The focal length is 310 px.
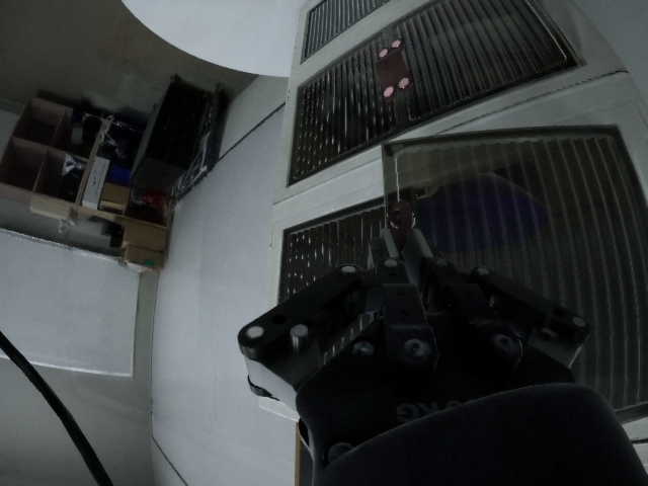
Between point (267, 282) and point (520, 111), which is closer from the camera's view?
point (520, 111)

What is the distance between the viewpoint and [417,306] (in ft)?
0.297

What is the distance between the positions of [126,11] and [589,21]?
1894 mm

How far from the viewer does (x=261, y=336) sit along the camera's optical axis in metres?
0.086

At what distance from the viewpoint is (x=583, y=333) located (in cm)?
7.7

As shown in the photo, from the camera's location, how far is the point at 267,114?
1.308 m

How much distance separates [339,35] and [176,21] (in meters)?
0.497

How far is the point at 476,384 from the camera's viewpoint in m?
0.068

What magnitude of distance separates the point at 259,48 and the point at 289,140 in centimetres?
47.0

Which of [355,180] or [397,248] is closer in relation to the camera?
[397,248]

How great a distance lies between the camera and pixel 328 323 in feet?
0.355

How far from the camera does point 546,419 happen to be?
0.031 metres

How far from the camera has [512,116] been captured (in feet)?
0.689

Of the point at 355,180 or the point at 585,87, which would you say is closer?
the point at 585,87

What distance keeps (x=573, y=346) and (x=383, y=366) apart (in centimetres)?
7.4

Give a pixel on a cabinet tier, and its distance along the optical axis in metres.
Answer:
(521,52), 0.209 metres

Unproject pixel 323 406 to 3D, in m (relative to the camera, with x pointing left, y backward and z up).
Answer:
(0.000, -0.065, -0.038)

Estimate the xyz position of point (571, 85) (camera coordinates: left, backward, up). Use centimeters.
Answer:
(-20.4, -17.1, 12.9)
